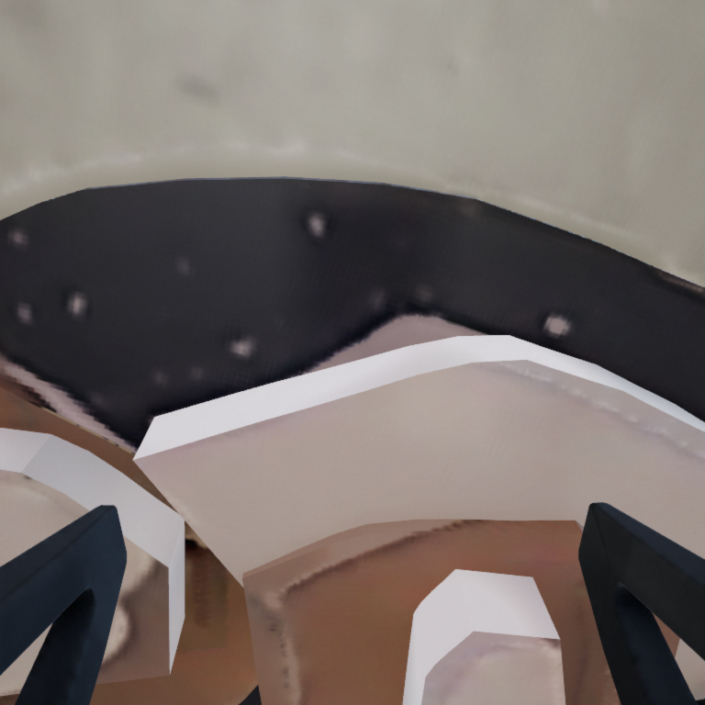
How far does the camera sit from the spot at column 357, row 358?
217 mm

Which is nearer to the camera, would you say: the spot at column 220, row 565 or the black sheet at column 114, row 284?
the black sheet at column 114, row 284

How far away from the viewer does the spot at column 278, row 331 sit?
211 mm

